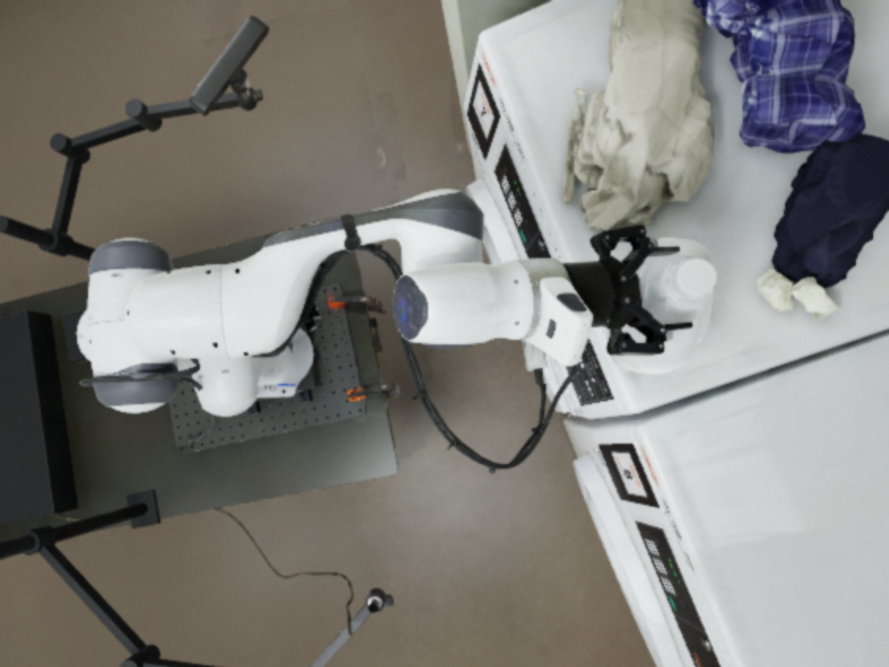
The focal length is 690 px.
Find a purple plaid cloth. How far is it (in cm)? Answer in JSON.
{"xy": [770, 47], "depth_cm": 91.9}
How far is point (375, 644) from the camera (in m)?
2.228
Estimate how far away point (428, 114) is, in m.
2.343
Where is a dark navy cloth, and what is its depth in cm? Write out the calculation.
Location: (828, 194)
Endpoints: (786, 200), (866, 243)
Apparent size = sqrt((866 - 786)**2 + (243 - 200)**2) = 91 px
Actual size ~ 12.7 cm
Depth = focal length * actual size / apparent size = 690 * 12.7 / 91 = 96.3 cm
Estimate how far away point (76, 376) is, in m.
1.680
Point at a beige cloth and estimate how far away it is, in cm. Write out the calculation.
Location: (647, 154)
Endpoints: (571, 115), (712, 115)
Apparent size = 712 - 571 = 141 px
Actual size ~ 20.3 cm
Depth = focal length * actual size / apparent size = 690 * 20.3 / 141 = 99.3 cm
